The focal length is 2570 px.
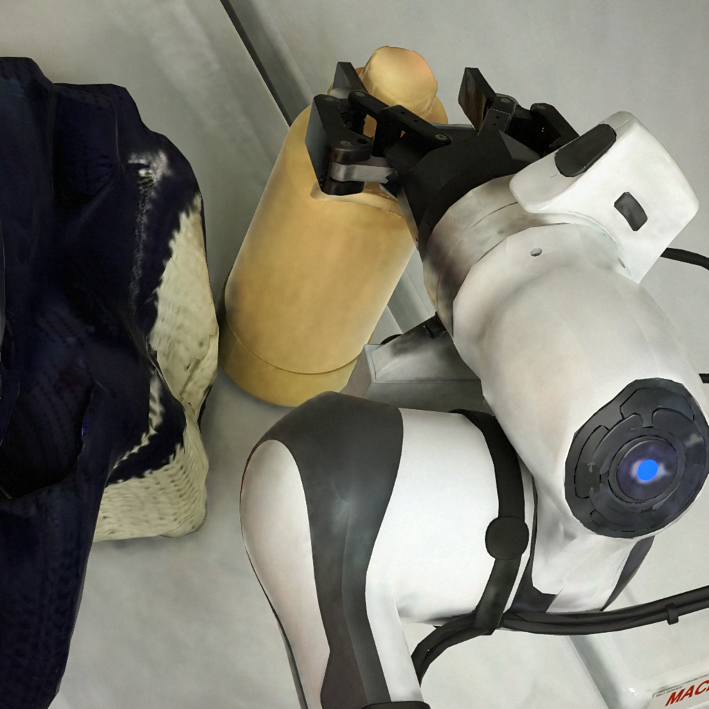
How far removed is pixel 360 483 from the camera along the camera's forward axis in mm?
1092

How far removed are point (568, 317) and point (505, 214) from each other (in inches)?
3.37

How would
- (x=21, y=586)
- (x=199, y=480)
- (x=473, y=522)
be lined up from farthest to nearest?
1. (x=199, y=480)
2. (x=21, y=586)
3. (x=473, y=522)

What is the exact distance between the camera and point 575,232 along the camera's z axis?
1148 mm

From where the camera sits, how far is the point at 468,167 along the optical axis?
1.216 meters

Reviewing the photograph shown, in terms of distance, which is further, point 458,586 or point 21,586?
point 21,586

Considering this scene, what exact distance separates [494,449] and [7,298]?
353 mm

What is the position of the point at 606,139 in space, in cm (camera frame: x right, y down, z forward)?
(11.5, -9.8, 116.8)

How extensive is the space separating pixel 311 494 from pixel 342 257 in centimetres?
31.6

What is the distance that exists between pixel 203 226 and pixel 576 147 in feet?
1.135

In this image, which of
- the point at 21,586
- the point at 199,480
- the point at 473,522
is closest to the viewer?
the point at 473,522

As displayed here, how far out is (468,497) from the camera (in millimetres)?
1114

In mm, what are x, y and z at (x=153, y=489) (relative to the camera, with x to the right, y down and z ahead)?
(-110, 74, 1403)

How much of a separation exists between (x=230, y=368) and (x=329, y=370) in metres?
0.061

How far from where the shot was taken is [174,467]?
4.587 ft

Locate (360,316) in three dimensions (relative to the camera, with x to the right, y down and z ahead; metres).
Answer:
(0.003, -0.022, 1.449)

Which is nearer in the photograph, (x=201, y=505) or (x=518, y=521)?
(x=518, y=521)

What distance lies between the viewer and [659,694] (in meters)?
1.496

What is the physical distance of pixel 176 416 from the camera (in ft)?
4.583

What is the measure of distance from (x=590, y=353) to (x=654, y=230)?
0.444 feet

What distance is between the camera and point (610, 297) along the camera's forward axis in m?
1.103

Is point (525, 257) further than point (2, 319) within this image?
No

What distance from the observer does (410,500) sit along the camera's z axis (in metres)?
1.103
